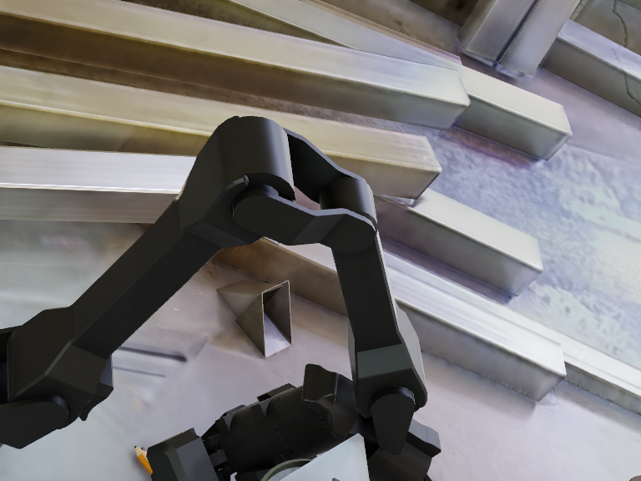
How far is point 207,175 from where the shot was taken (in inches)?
68.74

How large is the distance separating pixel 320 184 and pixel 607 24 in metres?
1.420

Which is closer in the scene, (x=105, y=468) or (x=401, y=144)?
(x=105, y=468)

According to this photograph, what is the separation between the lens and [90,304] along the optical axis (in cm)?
183.0

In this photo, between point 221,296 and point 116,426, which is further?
point 221,296

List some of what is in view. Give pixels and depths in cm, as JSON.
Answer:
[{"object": "steel tube", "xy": [394, 91], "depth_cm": 254.3}, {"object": "short metal stud offcut", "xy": [262, 321], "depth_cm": 225.4}, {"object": "metal tube", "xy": [497, 37], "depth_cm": 286.0}]

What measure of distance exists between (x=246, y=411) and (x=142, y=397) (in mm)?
175

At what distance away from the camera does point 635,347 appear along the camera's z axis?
2670mm

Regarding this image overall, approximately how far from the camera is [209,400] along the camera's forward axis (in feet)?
7.144

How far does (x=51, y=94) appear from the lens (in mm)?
2169

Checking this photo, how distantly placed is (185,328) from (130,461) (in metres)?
0.196

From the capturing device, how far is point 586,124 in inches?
115.55

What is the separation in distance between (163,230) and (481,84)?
1.014m

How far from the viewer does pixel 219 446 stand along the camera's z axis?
199.1cm

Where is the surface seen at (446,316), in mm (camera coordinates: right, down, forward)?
(125, 75, 2402)

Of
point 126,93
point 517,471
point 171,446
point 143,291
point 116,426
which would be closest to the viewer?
point 143,291

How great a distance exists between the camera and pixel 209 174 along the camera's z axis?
174.3 cm

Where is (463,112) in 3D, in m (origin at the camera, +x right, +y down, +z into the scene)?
(0.155, -0.138, 2.618)
